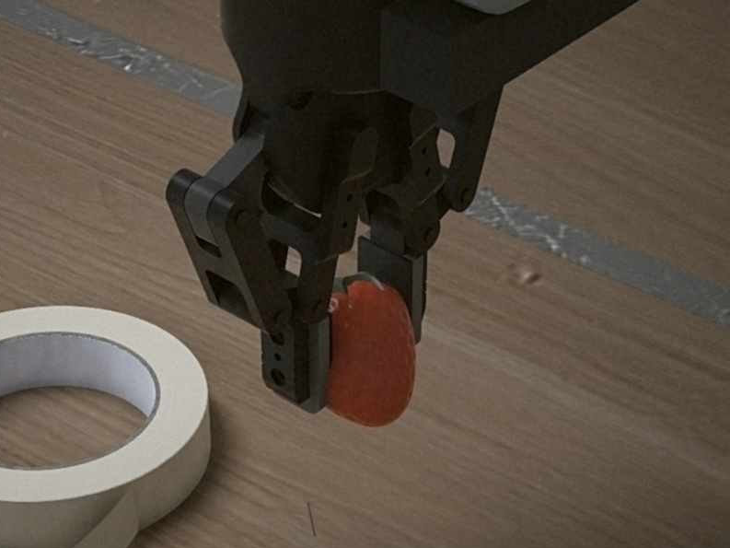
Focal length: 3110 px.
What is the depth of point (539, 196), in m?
1.248
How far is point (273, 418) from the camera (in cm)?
113.4
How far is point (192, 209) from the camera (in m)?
0.910
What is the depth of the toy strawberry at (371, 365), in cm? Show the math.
Physical size ~ 4.9 cm
Endpoints: (370, 427), (373, 274)
Apparent size = sqrt((373 - 370)**2 + (427 - 274)**2) = 153 px
Depth = focal length * physical size / apparent size = 3110 * 4.9 / 153 = 99.6 cm
